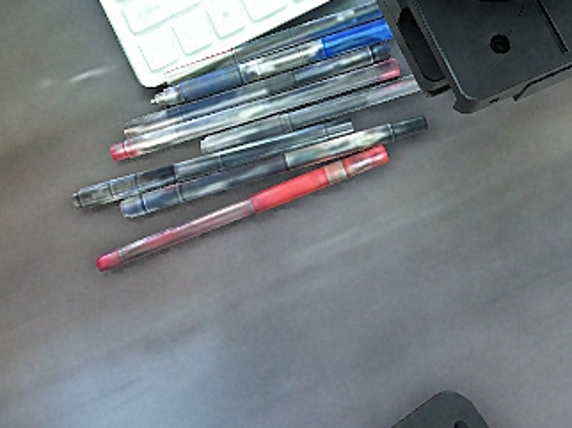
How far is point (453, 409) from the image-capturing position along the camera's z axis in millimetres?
310

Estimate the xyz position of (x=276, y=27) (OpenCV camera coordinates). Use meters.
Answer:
(-0.005, -0.097, 0.371)

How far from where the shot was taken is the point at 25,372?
0.364 metres

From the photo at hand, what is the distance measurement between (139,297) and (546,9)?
24.3 centimetres

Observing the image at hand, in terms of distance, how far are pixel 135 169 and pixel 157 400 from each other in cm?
11.1

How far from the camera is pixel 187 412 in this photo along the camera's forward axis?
0.353m

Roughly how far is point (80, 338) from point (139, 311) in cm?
3.0

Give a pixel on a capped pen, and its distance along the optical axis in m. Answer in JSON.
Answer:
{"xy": [190, 169], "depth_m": 0.357}

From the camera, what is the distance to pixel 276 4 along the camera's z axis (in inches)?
14.18

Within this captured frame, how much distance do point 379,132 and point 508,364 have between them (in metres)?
0.125

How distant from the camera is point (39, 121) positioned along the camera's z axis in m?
0.379

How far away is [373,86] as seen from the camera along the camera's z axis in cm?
36.1

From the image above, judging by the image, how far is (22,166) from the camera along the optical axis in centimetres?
37.8

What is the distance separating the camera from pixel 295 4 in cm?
36.1

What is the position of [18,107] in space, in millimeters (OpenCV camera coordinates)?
(-137, -56, 382)

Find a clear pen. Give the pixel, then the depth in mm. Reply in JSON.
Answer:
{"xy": [215, 141], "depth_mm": 357}

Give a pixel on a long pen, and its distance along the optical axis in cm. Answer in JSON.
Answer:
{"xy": [318, 27], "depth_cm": 35.9}

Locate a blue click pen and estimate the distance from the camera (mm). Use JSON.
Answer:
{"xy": [171, 96], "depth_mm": 364}
